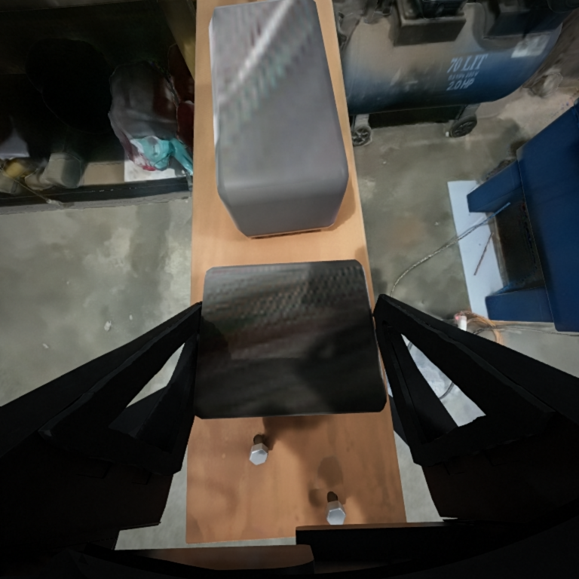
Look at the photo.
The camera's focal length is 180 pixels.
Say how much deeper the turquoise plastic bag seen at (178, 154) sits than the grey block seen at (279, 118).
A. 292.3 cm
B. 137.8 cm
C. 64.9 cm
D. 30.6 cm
C

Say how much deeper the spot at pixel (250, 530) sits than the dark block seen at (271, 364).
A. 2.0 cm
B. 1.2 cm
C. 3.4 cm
C

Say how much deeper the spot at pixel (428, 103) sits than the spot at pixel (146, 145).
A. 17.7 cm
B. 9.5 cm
A

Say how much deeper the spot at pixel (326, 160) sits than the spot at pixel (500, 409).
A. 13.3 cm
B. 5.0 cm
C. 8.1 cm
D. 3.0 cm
B

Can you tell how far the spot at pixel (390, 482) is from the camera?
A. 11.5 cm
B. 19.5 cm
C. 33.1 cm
A

